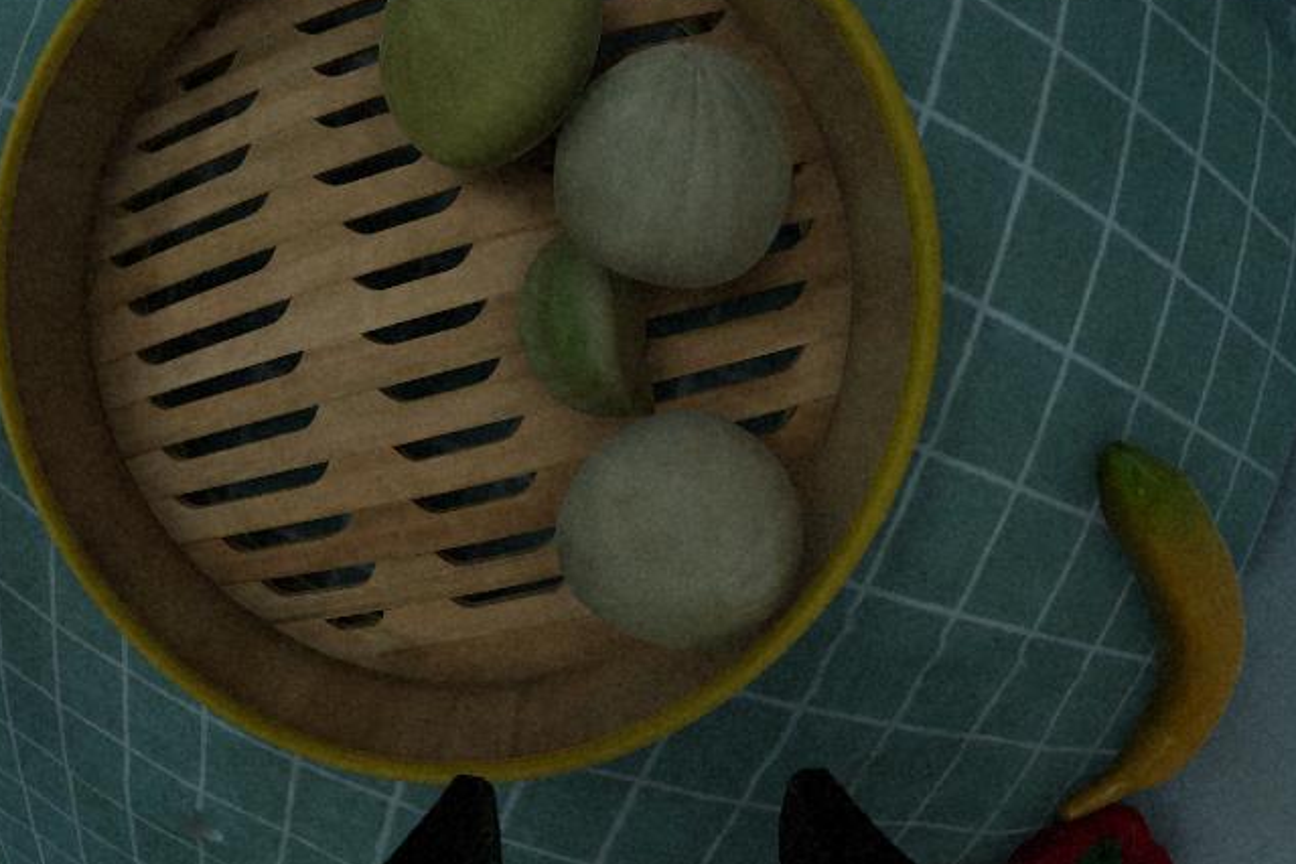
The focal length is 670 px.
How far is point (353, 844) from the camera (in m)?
0.20
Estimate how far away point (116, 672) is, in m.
0.19
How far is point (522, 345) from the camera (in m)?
0.15
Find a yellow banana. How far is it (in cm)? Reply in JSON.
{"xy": [1169, 524], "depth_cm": 16.6}
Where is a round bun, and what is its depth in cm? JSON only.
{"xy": [712, 530], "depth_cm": 11.9}
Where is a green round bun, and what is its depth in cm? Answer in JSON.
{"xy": [522, 43], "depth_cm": 10.4}
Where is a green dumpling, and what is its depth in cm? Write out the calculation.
Position in the image: (577, 301)
Opposite edges: (519, 334), (644, 320)
Size in the image = √((644 - 519)² + (334 - 320)²) = 126 px
True size ≈ 2.8 cm
Depth = focal length × true size / size in the image = 670 × 2.8 / 126 = 14.9 cm
